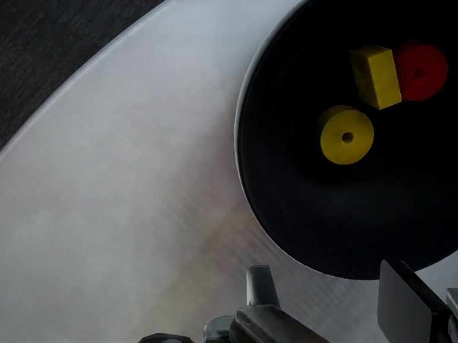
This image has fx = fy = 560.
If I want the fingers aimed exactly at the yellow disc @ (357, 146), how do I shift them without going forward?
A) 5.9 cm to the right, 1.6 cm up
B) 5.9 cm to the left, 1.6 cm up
A
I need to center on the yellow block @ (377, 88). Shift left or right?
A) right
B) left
A
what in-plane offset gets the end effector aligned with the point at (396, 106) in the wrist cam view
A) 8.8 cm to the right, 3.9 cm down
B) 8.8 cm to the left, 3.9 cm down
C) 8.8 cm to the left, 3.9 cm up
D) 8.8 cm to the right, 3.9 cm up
D
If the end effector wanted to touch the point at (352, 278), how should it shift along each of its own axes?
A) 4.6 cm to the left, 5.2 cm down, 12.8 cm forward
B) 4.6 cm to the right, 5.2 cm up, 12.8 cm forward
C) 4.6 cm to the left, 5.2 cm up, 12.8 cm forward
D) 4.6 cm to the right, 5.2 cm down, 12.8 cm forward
D
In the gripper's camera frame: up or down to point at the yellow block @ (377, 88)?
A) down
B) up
B
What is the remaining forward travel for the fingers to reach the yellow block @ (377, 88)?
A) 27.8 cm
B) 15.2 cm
B
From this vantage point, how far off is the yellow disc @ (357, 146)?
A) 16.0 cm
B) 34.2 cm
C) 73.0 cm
B
